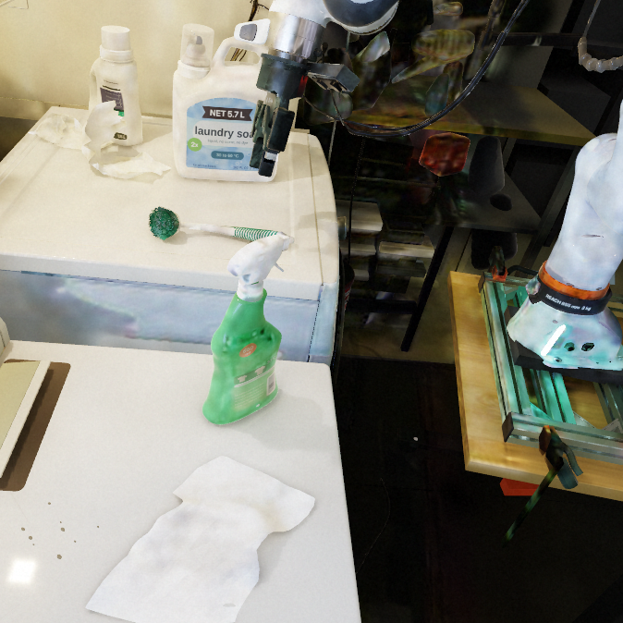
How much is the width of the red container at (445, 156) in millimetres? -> My estimate is 140 mm.
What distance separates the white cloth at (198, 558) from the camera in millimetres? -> About 613 mm.
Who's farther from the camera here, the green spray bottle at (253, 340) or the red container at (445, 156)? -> The red container is deeper.
